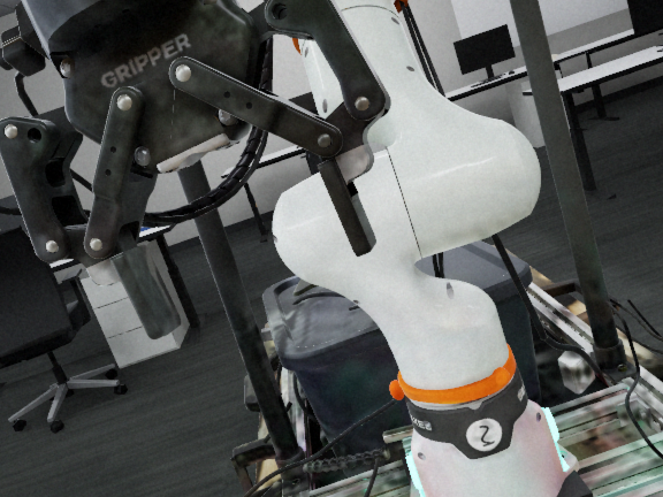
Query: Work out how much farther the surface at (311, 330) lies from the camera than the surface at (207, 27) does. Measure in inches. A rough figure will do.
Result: 28in
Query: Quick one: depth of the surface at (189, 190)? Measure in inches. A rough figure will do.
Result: 33in
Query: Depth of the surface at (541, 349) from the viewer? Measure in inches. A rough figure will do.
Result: 45in
